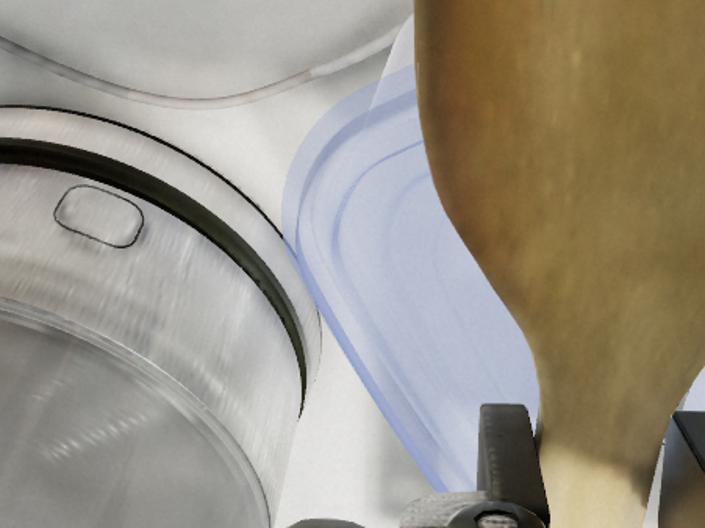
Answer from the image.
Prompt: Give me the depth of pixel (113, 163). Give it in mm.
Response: Approximately 292 mm.

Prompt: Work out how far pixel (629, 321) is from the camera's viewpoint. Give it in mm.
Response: Approximately 141 mm.

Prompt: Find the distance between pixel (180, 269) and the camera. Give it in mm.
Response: Approximately 281 mm.

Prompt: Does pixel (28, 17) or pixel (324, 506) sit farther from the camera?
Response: Pixel (324, 506).

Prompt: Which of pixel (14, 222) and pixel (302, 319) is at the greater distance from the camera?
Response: Pixel (302, 319).

